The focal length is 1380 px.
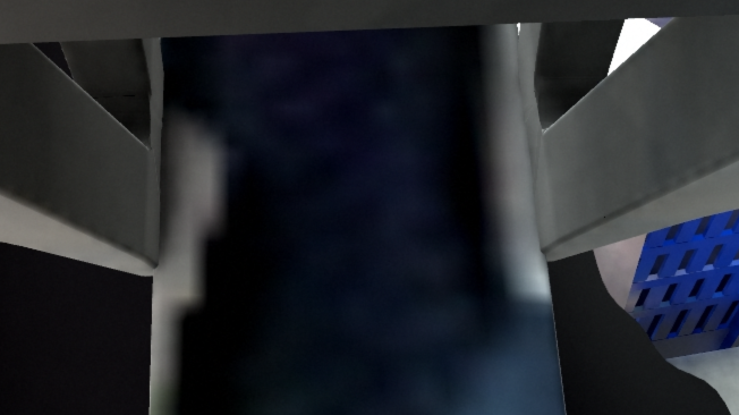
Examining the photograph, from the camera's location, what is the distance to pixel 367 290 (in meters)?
0.116

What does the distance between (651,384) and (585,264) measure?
0.124 ft

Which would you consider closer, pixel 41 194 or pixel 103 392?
pixel 41 194

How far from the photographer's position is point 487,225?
119 mm

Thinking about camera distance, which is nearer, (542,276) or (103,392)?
(542,276)

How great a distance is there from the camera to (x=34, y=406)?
324mm

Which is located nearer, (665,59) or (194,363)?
(665,59)

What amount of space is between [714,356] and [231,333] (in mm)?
917

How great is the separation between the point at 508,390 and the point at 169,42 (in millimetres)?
45

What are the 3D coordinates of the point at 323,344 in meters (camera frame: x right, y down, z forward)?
(-0.004, 0.011, 0.114)

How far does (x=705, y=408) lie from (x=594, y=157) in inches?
12.68

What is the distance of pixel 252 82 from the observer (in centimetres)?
12.6

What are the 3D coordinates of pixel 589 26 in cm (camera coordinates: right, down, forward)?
(1.8, -1.5, 11.5)

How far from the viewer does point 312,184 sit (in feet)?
0.398

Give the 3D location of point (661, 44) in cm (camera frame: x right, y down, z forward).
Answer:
(1.7, -1.0, 8.2)

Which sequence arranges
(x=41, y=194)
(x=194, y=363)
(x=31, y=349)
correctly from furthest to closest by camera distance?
1. (x=31, y=349)
2. (x=194, y=363)
3. (x=41, y=194)

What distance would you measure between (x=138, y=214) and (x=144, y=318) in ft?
0.741

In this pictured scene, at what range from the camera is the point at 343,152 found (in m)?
0.123

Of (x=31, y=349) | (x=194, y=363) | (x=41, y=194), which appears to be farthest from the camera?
(x=31, y=349)

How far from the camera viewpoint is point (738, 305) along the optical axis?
3.601 ft

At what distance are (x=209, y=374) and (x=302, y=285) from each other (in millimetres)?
11

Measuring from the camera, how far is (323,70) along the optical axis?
0.417 ft

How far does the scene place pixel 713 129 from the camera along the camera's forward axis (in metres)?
0.073
